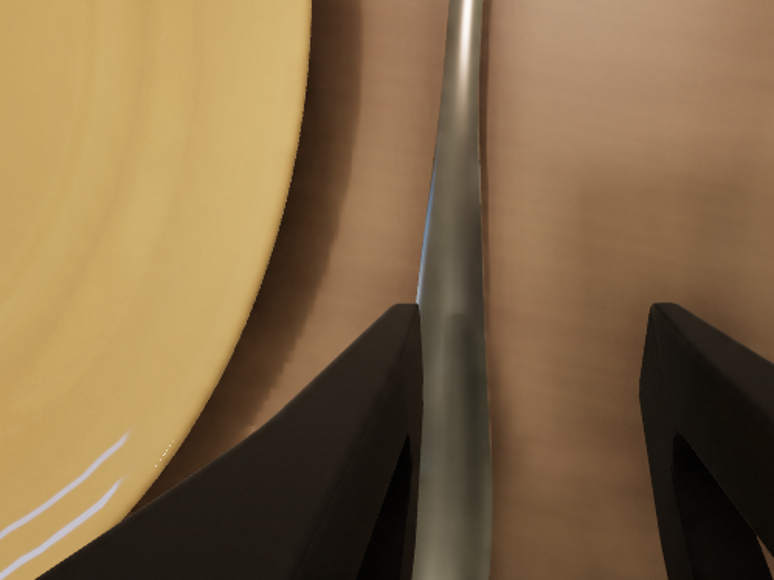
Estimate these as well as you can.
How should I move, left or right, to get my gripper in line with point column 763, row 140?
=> right
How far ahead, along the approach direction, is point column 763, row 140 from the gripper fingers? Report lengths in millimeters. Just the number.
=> 30
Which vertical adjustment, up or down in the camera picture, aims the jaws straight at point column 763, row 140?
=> up
